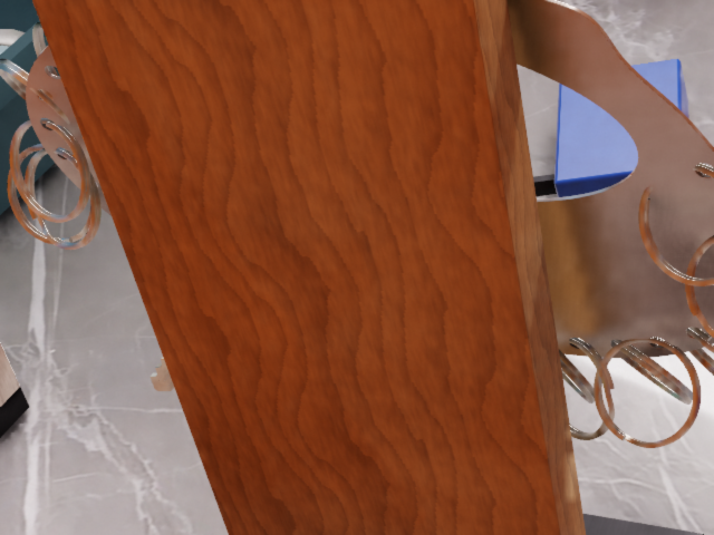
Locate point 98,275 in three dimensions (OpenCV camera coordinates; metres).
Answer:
(-0.094, 0.003, 0.657)

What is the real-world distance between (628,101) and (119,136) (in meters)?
0.102

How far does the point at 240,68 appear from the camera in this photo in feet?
1.114

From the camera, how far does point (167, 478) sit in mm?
581

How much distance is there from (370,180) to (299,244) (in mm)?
28

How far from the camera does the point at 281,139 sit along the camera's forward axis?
349mm

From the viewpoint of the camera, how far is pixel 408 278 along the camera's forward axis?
365 millimetres

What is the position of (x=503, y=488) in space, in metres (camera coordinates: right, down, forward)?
(0.033, 0.050, 0.405)

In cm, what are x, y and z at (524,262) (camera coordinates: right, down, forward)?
(3.3, -0.1, 35.7)

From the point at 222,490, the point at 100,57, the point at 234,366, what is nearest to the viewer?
the point at 100,57

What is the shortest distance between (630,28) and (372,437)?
342mm

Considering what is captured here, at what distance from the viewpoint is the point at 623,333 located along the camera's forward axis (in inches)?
15.52

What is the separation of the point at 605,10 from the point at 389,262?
379 millimetres

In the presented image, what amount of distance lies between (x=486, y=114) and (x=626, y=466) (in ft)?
0.817

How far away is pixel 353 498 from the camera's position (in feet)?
1.406

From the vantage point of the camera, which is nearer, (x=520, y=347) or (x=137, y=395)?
(x=520, y=347)

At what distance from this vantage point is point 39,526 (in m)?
0.576

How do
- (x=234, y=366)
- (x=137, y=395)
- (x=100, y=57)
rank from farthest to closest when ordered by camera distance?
(x=137, y=395) > (x=234, y=366) > (x=100, y=57)

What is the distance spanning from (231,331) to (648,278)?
92 millimetres

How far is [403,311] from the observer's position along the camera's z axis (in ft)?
1.225

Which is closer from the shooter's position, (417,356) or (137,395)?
(417,356)

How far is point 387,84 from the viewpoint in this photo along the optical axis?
32.9 centimetres

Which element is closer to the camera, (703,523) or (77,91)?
(77,91)
